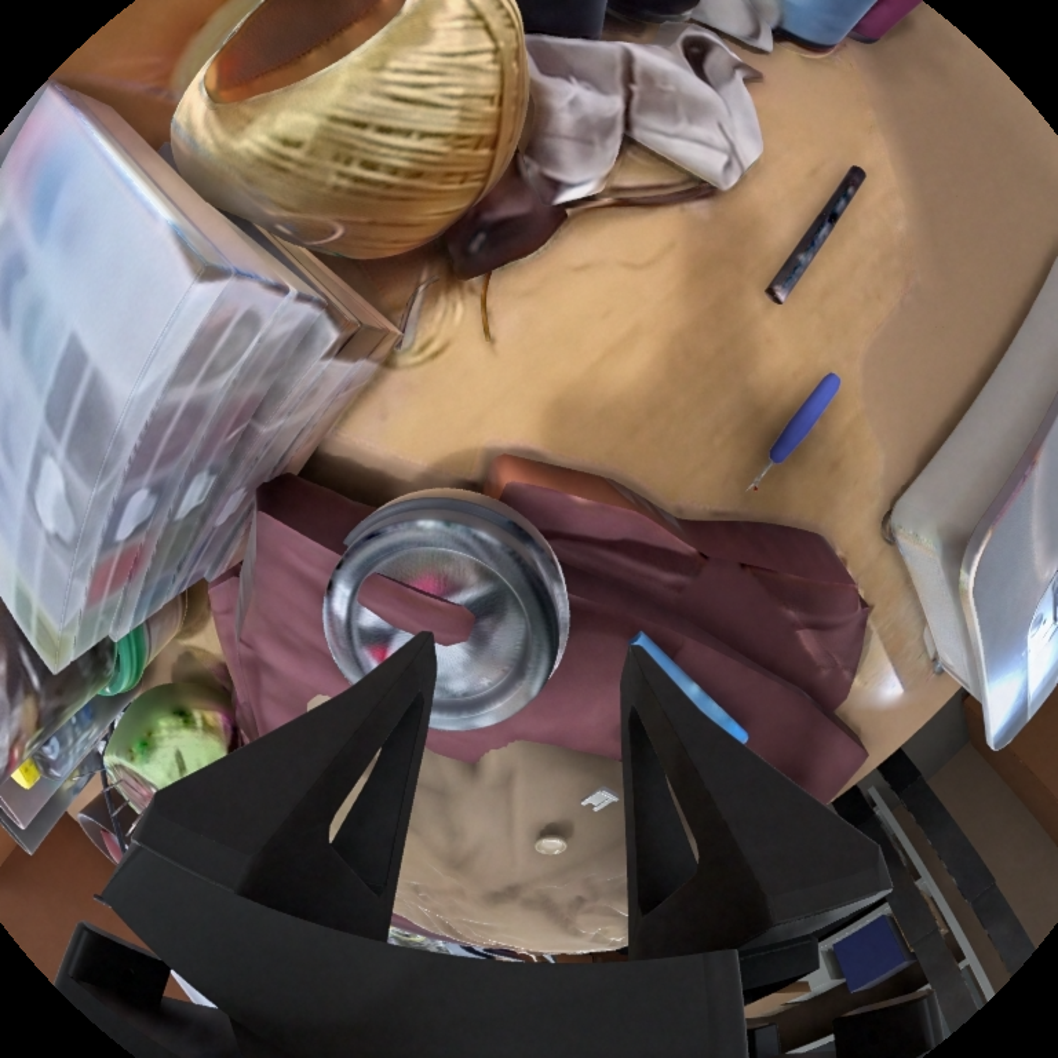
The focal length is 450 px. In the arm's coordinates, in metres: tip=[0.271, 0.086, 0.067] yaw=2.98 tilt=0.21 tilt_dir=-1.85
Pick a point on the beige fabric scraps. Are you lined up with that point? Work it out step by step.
Beige fabric scraps: at (682, 97)
Where the gripper would land: (531, 610)
Gap right in the picture ≈ 0.045 m
Gap up in the picture ≈ 0.185 m
Picture right, in the arm's axes = (cos(yaw), sin(yaw)) = (cos(2.98), sin(2.98)) = (-0.987, 0.161)
Picture up, in the arm's axes = (-sin(yaw), cos(yaw)) = (-0.161, -0.987)
Move = gap right × picture right + gap up × picture up = 0.045 × (-0.987, 0.161) + 0.185 × (-0.161, -0.987) = (-0.074, -0.175) m
Goal = tip + move = (0.271, 0.086) + (-0.074, -0.175) = (0.197, -0.089) m
Length of the move = √((-0.074)² + (-0.175)²) = 0.190 m
Lined up (within 0.02 m)? 0.190 ≥ 0.02, so no
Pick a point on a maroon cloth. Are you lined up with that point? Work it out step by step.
Maroon cloth: at (787, 617)
Where the gripper would land: (531, 610)
Gap right in the picture ≈ 0.107 m
Gap up in the picture ≈ -0.018 m
Picture right, in the arm's axes = (cos(yaw), sin(yaw)) = (cos(2.98), sin(2.98)) = (-0.987, 0.161)
Picture up, in the arm's axes = (-sin(yaw), cos(yaw)) = (-0.161, -0.987)
Move = gap right × picture right + gap up × picture up = 0.107 × (-0.987, 0.161) + (-0.018) × (-0.161, -0.987) = (-0.103, 0.035) m
Goal = tip + move = (0.271, 0.086) + (-0.103, 0.035) = (0.168, 0.121) m
Length of the move = √((-0.103)² + 0.035²) = 0.109 m
Lined up (within 0.02 m)? 0.109 ≥ 0.02, so no
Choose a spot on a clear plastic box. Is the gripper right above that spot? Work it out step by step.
Clear plastic box: at (278, 418)
Where the gripper would land: (531, 610)
Gap right in the picture ≈ -0.077 m
Gap up in the picture ≈ 0.054 m
Picture right, in the arm's axes = (cos(yaw), sin(yaw)) = (cos(2.98), sin(2.98)) = (-0.987, 0.161)
Picture up, in the arm's axes = (-sin(yaw), cos(yaw)) = (-0.161, -0.987)
Move = gap right × picture right + gap up × picture up = -0.077 × (-0.987, 0.161) + 0.054 × (-0.161, -0.987) = (0.067, -0.066) m
Goal = tip + move = (0.271, 0.086) + (0.067, -0.066) = (0.338, 0.020) m
Length of the move = √(0.067² + (-0.066)²) = 0.094 m
Lined up (within 0.02 m)? 0.094 ≥ 0.02, so no
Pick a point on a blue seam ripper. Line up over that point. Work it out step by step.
Blue seam ripper: at (799, 427)
Where the gripper would land: (531, 610)
Gap right in the picture ≈ 0.103 m
Gap up in the picture ≈ 0.059 m
Picture right, in the arm's axes = (cos(yaw), sin(yaw)) = (cos(2.98), sin(2.98)) = (-0.987, 0.161)
Picture up, in the arm's axes = (-sin(yaw), cos(yaw)) = (-0.161, -0.987)
Move = gap right × picture right + gap up × picture up = 0.103 × (-0.987, 0.161) + 0.059 × (-0.161, -0.987) = (-0.111, -0.042) m
Goal = tip + move = (0.271, 0.086) + (-0.111, -0.042) = (0.160, 0.044) m
Length of the move = √((-0.111)² + (-0.042)²) = 0.119 m
Lined up already (within 0.02 m)? 0.119 ≥ 0.02, so no
